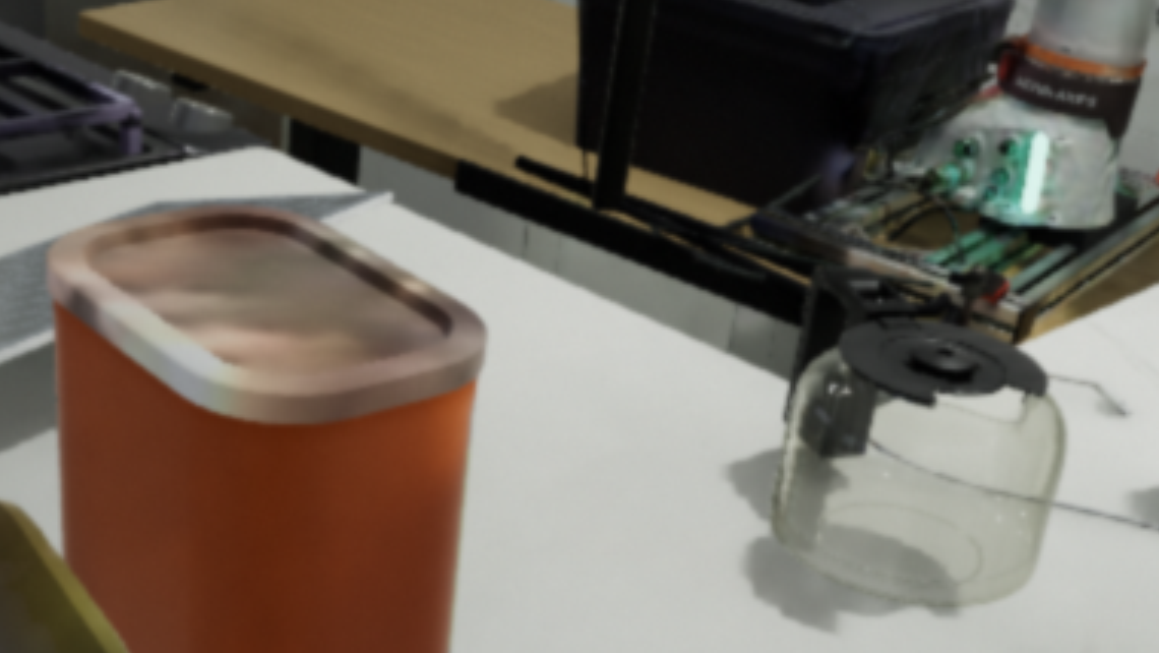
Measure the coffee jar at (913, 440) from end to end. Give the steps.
True size ≈ 12.4 cm
Edge pixels: (784, 415), (1062, 469)
Apparent size = √((1062 − 784)² + (469 − 415)²) = 283 px
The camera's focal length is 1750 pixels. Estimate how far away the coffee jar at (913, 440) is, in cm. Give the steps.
Distance = focal length × true size ÷ apparent size = 1750 × 12.4 ÷ 283 = 76.7 cm
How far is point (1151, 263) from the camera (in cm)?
179.8
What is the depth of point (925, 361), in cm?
77.1
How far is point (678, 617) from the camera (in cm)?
75.1
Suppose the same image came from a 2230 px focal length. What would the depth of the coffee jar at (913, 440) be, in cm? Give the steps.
Distance = focal length × true size ÷ apparent size = 2230 × 12.4 ÷ 283 = 97.7 cm
